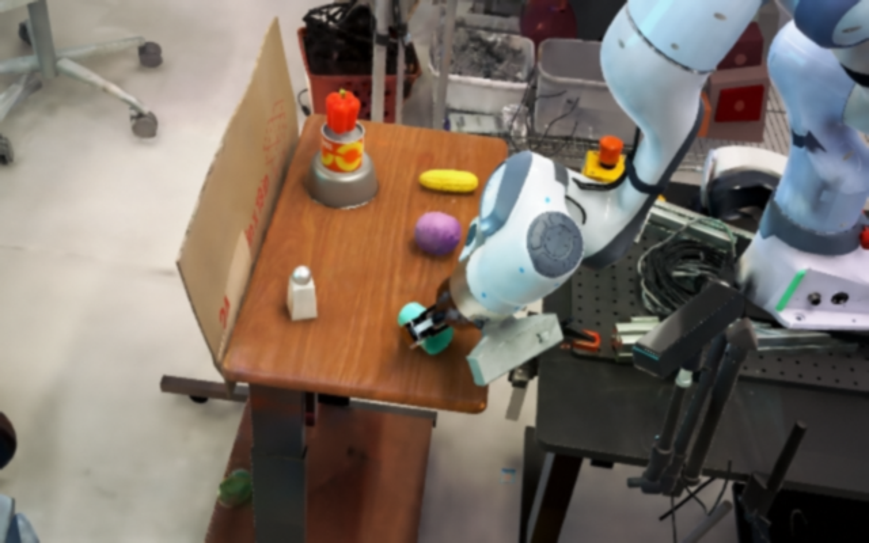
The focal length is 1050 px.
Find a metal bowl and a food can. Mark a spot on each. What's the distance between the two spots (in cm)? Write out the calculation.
Metal bowl: at (334, 183), depth ≈ 159.3 cm
Food can: at (348, 155), depth ≈ 157.9 cm
Difference in the image plane ≈ 4.7 cm
Depth difference = 159.3 − 157.9 = 1.4 cm
Straight-line distance = √(difference in the image plane² + depth difference²) = √(4.7² + 1.4²) = 4.9 cm
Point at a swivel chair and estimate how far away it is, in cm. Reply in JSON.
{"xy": [42, 37], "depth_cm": 290.0}
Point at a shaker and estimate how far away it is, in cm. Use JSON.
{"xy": [306, 295], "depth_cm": 140.6}
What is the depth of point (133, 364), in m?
2.345
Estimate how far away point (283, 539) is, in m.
1.672
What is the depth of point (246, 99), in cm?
154.2
